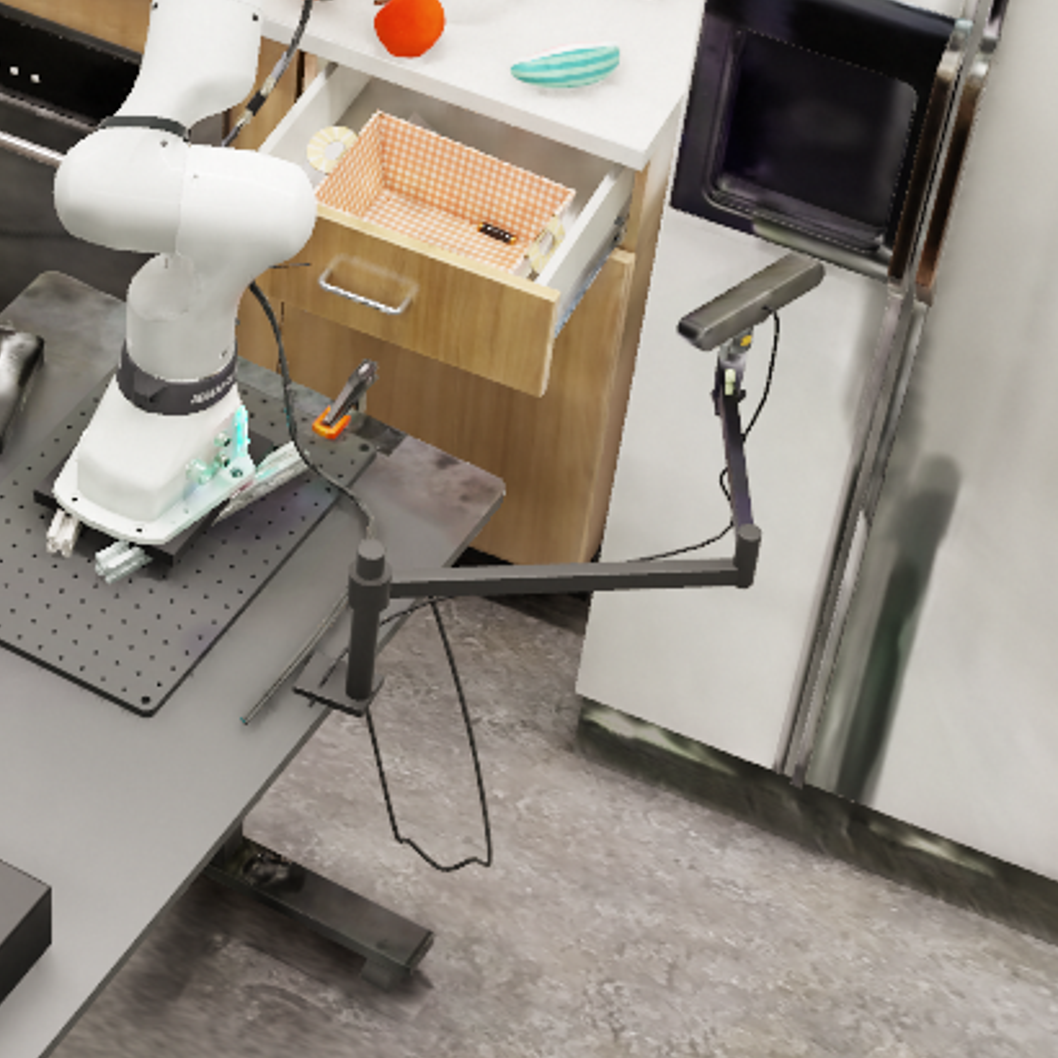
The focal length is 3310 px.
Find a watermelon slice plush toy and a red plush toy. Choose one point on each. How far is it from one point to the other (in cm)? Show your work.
Watermelon slice plush toy: at (579, 73), depth ≈ 388.1 cm
Red plush toy: at (396, 29), depth ≈ 388.3 cm
Gap in the image plane ≈ 22.1 cm
Depth gap = 388.3 − 388.1 = 0.2 cm
Total distance = √(gap in the image plane² + depth gap²) = √(22.1² + 0.2²) = 22.1 cm
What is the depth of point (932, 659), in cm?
395.5
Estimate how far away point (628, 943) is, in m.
4.161
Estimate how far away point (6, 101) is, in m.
4.231
